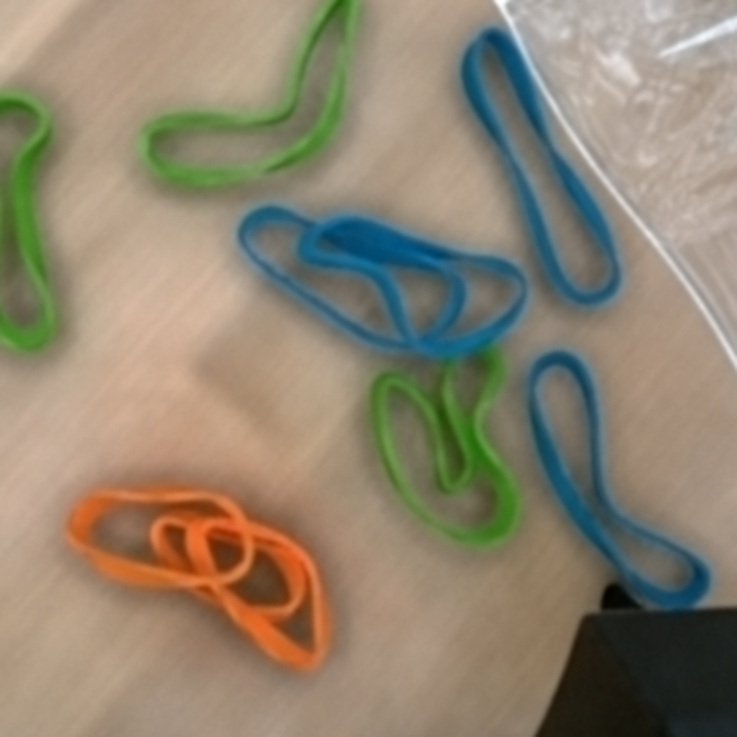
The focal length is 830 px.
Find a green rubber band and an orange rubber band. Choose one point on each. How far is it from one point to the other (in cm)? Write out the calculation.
Green rubber band: at (21, 342), depth ≈ 20.6 cm
Orange rubber band: at (146, 576), depth ≈ 20.3 cm
Gap across the image ≈ 6.5 cm
Depth gap = 20.6 - 20.3 = 0.3 cm
Distance = √(gap across the image² + depth gap²) = √(6.5² + 0.3²) = 6.5 cm
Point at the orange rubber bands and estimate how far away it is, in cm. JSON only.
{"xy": [269, 639], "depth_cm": 20.4}
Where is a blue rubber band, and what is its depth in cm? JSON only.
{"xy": [692, 596], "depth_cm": 22.2}
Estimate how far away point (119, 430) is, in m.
0.219
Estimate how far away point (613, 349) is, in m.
0.230
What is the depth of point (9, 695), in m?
0.214
